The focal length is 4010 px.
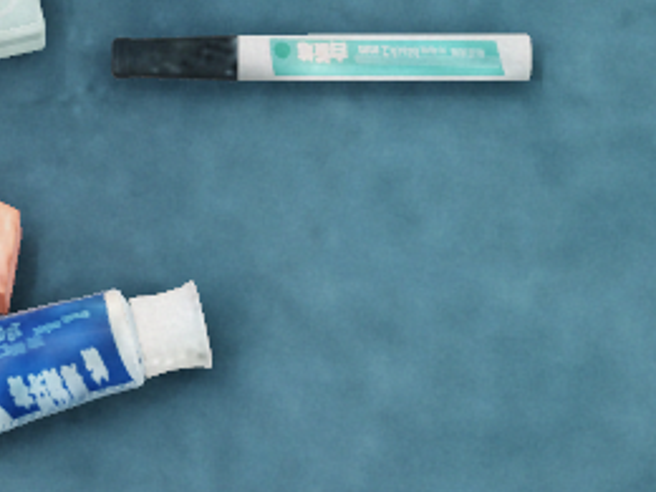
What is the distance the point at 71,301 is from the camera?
4.407 feet

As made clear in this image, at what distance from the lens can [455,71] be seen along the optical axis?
1.391 metres

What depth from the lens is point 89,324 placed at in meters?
1.332

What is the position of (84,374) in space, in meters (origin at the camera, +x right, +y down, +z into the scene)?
(-0.081, 0.043, 1.331)

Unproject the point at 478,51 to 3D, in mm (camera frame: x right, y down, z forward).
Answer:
(52, -67, 1389)

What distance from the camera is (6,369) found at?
132.9cm

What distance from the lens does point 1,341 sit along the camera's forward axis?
4.372 feet

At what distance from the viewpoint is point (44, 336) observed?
133.2 cm

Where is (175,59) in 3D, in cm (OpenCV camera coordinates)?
(-5.3, -6.5, 138.6)

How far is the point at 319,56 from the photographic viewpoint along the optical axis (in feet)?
4.552

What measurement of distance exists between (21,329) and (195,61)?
11.9cm

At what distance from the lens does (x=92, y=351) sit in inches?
52.35

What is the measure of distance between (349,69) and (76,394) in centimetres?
15.3

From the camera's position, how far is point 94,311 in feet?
4.379
